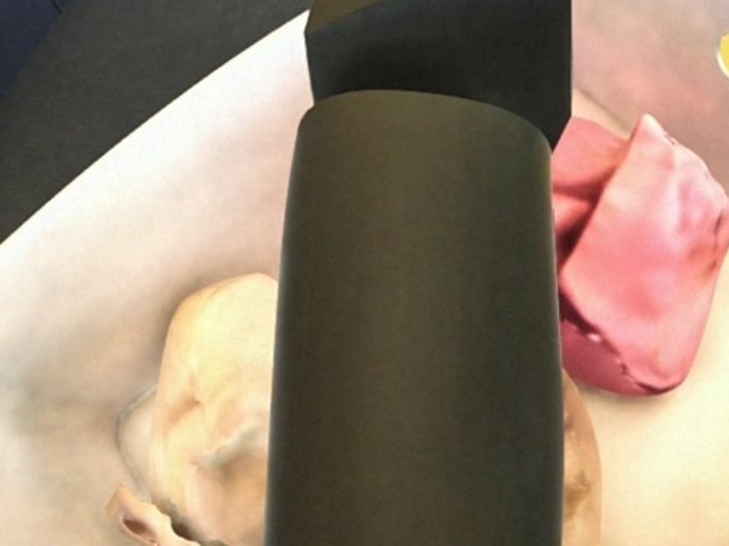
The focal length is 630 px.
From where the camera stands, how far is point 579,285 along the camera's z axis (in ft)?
0.852

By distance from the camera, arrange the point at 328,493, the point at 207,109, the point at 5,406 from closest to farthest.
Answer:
the point at 328,493 < the point at 207,109 < the point at 5,406

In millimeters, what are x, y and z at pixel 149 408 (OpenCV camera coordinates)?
(-124, 76, 339)

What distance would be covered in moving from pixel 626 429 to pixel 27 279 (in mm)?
287

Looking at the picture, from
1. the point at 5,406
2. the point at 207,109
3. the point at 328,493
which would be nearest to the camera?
the point at 328,493

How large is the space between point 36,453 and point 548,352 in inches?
10.33

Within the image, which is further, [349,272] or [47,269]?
[47,269]

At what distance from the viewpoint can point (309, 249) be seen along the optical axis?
0.204 feet

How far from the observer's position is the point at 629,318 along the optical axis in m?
0.252

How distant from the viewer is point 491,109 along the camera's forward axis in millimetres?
64

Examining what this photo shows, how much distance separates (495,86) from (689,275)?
0.238 meters

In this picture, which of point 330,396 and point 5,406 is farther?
point 5,406

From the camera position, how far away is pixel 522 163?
0.063 meters

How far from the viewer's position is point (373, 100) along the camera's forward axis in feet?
0.212

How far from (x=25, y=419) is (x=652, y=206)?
0.305 metres

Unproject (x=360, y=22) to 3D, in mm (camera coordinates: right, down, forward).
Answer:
(-1, -28, 66)

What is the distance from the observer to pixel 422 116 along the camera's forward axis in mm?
63

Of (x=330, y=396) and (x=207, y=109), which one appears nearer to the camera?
(x=330, y=396)

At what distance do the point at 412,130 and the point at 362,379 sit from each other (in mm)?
26

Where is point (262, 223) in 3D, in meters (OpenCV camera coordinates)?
(-0.050, -0.024, 0.301)

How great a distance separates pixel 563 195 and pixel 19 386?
272 millimetres

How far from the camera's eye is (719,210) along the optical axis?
0.857 feet

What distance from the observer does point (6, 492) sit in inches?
8.16
